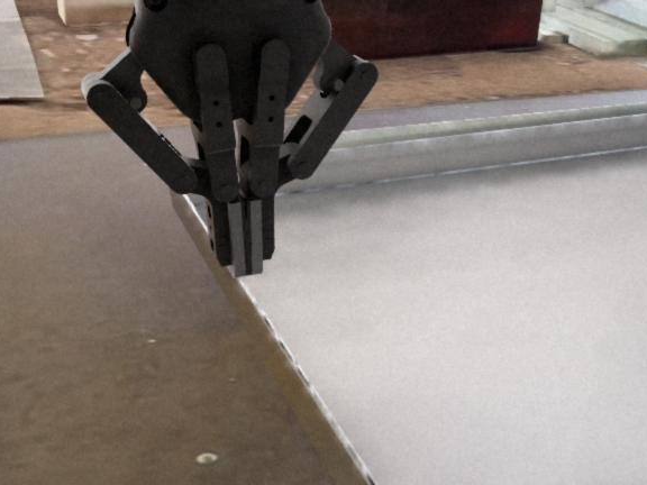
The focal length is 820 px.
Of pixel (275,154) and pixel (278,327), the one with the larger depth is pixel (278,327).
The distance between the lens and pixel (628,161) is 0.660 m.
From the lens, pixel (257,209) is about 0.363 m away.
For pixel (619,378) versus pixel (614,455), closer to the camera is pixel (614,455).
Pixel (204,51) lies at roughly 0.321 m from the camera.
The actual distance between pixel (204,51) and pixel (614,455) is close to 0.221 m.
